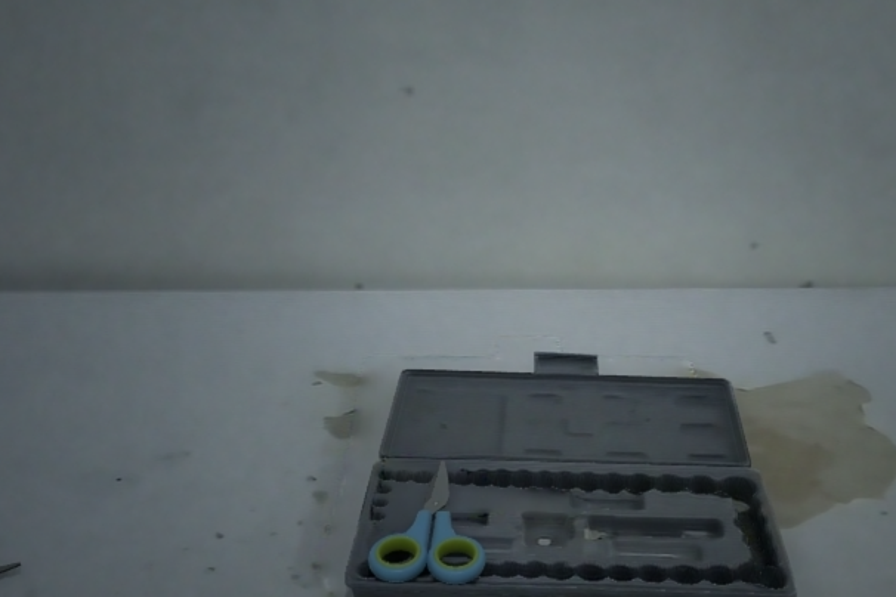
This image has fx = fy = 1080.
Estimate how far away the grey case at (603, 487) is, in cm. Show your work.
Physical size ≈ 24.9 cm
Edge pixels: (368, 480), (768, 493)
Apparent size = √((768 − 368)² + (493 − 480)²) = 400 px
Distance = focal length × physical size ÷ apparent size = 1080 × 24.9 ÷ 400 = 67.2 cm
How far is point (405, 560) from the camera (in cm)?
59.5
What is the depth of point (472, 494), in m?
0.658
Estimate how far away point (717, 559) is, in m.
0.607
